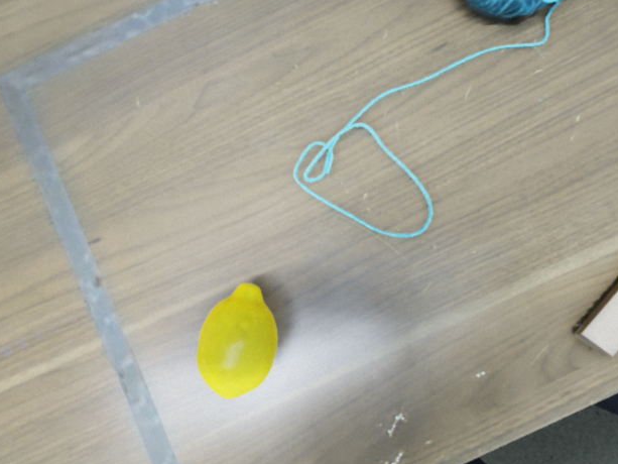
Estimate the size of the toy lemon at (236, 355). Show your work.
Real size: about 7.9 cm
Endpoints: (236, 288), (236, 397)
Size in the image = 397 - 288 = 109 px
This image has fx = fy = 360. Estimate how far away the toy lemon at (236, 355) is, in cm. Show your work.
Distance = focal length * real size / size in the image = 360 * 7.9 / 109 = 26.1 cm
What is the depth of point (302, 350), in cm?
30.3
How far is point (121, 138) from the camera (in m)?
0.31
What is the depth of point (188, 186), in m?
0.31
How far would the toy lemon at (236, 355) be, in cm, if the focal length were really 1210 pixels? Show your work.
Distance = focal length * real size / size in the image = 1210 * 7.9 / 109 = 87.7 cm
